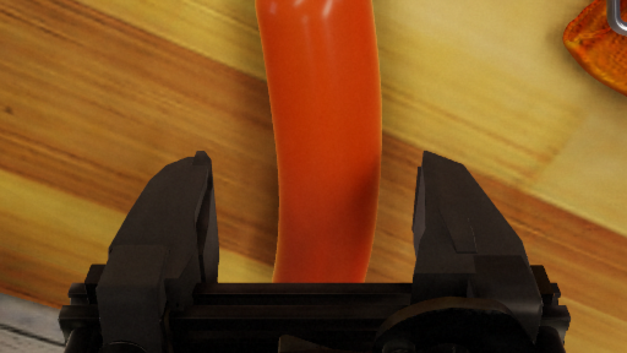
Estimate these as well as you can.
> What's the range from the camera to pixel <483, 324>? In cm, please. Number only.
12.5
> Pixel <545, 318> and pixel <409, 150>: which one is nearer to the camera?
pixel <545, 318>
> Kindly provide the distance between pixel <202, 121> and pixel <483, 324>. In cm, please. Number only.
10.5
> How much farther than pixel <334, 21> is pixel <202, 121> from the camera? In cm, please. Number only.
4.4
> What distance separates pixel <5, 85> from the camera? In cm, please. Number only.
19.4
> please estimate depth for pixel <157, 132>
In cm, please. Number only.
20.2
